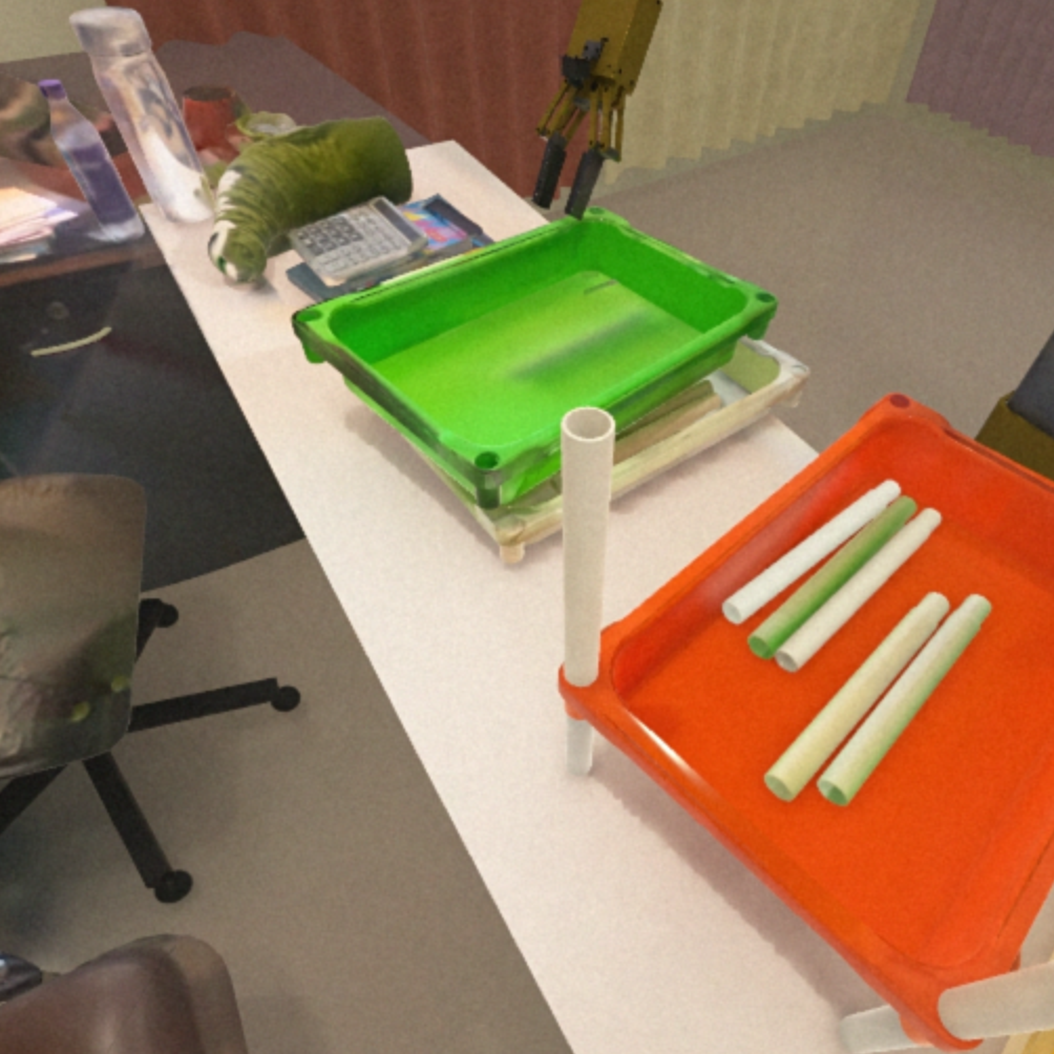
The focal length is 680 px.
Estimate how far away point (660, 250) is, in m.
0.842
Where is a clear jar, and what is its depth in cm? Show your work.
Position in the image: (120, 66)
Edges: (124, 139), (180, 114)
Apparent size = √((180 − 124)² + (139 − 114)²) = 61 px
Actual size ≈ 8.5 cm
Depth = focal length × actual size / apparent size = 680 × 8.5 / 61 = 94.8 cm
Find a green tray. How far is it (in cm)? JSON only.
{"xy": [450, 364], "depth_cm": 77.4}
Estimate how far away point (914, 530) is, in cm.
61.2
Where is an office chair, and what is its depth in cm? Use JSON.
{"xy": [15, 593], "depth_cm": 89.2}
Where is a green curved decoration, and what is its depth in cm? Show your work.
Position in the image: (248, 215)
Edges: (216, 213), (392, 125)
Apparent size = √((392 − 216)² + (213 − 125)²) = 197 px
Actual size ≈ 29.8 cm
Depth = focal length × actual size / apparent size = 680 × 29.8 / 197 = 102.9 cm
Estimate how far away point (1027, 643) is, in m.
0.573
